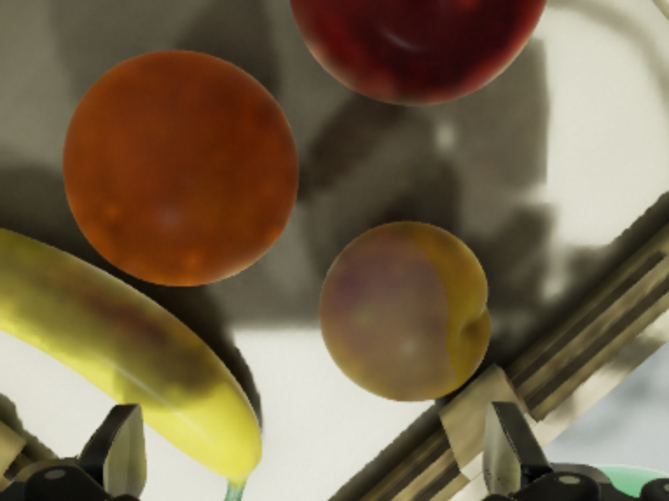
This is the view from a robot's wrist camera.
**If I'm looking through this camera, how far away is the point at x=346, y=142? [centimeters] A rough figure will do.**
Approx. 29 cm.

**Compare the depth of the small round fruit located at x=420, y=278 and the point at x=654, y=365. Which is farther?**
The point at x=654, y=365.

**Out of the orange fruit located at x=226, y=180 and the point at x=149, y=348, which one is the farther away?**
The point at x=149, y=348.

